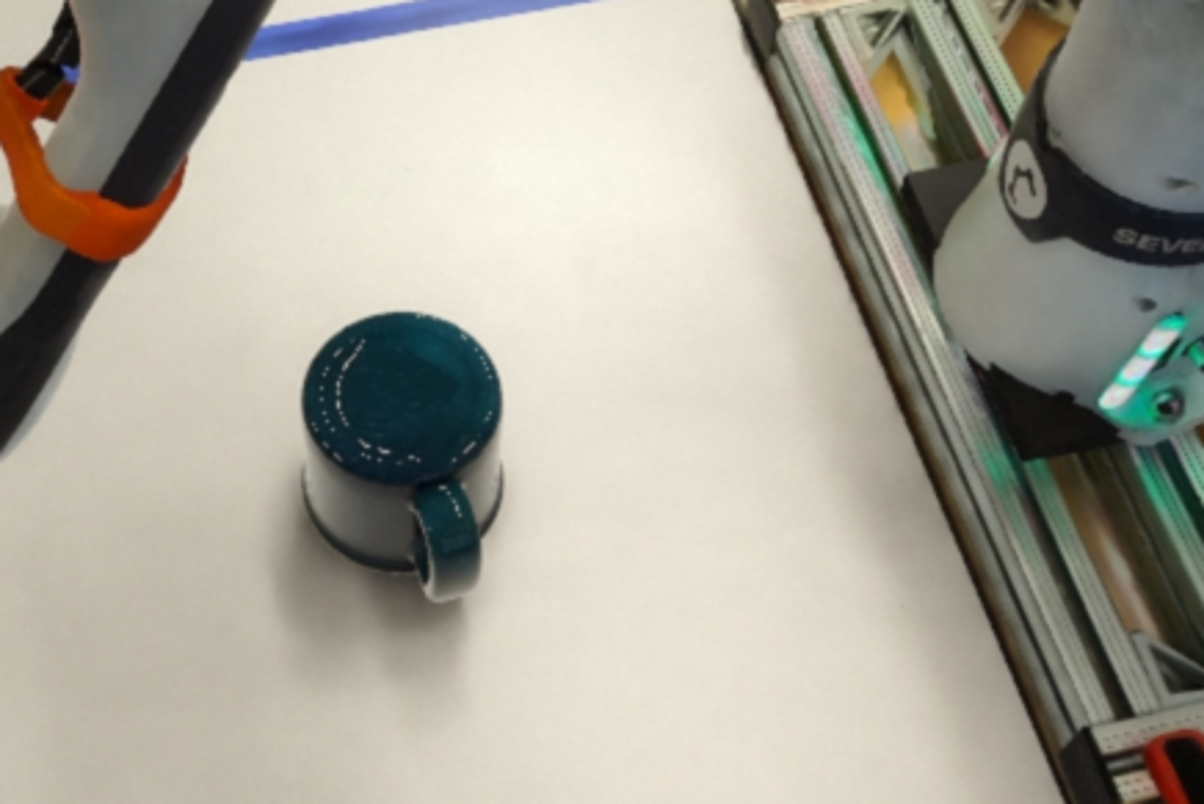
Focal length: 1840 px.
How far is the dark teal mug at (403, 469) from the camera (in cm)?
92.7
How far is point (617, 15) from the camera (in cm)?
109.4
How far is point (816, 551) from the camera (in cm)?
92.5
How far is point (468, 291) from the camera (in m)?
1.00
